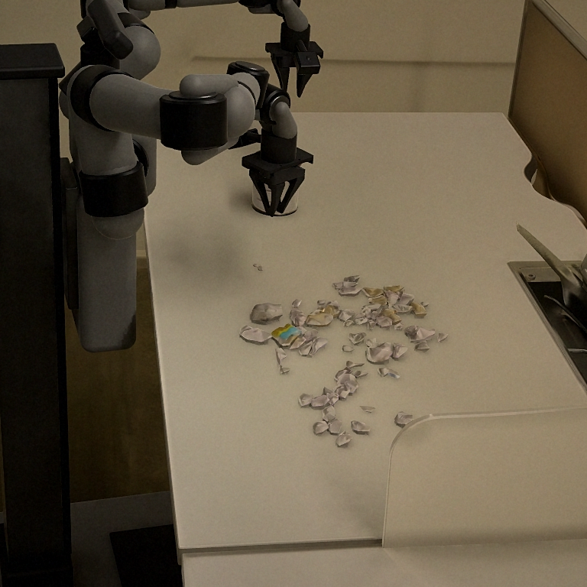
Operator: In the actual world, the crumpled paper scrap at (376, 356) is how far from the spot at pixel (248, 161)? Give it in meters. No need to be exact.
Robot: ~0.4 meters.
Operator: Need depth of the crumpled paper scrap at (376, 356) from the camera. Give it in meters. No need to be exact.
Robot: ~2.0 meters.
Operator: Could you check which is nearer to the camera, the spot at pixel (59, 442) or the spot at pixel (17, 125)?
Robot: The spot at pixel (17, 125).
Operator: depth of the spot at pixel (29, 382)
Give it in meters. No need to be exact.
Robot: ~2.2 meters.
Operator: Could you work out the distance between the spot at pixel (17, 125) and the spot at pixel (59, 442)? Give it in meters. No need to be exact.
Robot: ~0.6 meters.
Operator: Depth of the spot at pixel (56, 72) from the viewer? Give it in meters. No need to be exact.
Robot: ~2.0 meters.
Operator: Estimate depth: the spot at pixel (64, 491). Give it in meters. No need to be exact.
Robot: ~2.4 meters.
